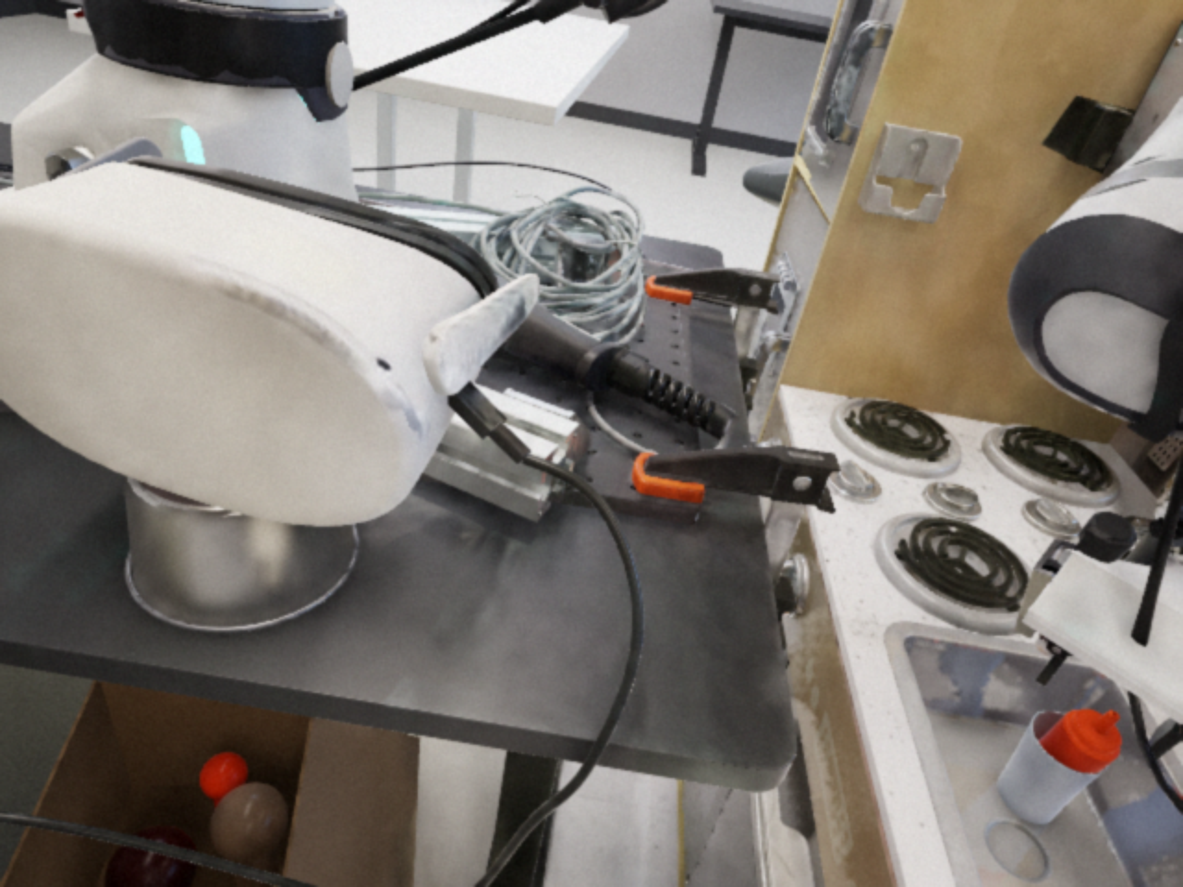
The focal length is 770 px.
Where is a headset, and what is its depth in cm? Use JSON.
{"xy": [318, 335], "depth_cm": 22.4}
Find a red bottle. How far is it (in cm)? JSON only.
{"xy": [1076, 738], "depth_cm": 49.2}
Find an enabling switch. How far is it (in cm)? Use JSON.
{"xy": [564, 355], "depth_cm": 47.1}
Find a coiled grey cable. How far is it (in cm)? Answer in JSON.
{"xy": [629, 248], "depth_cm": 59.0}
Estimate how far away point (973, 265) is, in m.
0.781
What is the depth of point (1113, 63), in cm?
67.5
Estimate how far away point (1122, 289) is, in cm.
28.5
